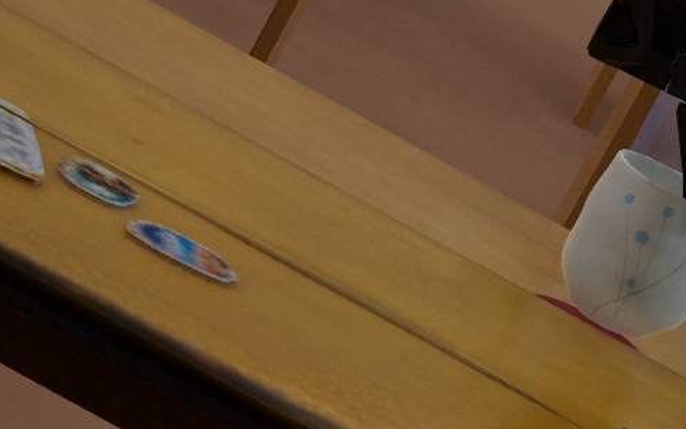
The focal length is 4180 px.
Measured in 3D, the distance from the sticker seen at (102, 179) to pixel (130, 131) is 13 cm.
Measured from the camera, pixel (130, 304) is 211 cm away.
Seen from the camera, pixel (130, 131) lies at a depth of 242 cm.
Measured from the camera, the sticker seen at (102, 179) is 229 cm away.
From pixel (59, 154) to the white mug seen at (617, 258) it is 49 cm.
In this photo, of pixel (671, 332) and pixel (95, 100), the one closer to the camera is pixel (95, 100).
From the viewpoint of this photo, the white mug seen at (617, 258) is 266 cm away.
The picture puts pixel (59, 154) at a depth of 230 cm.
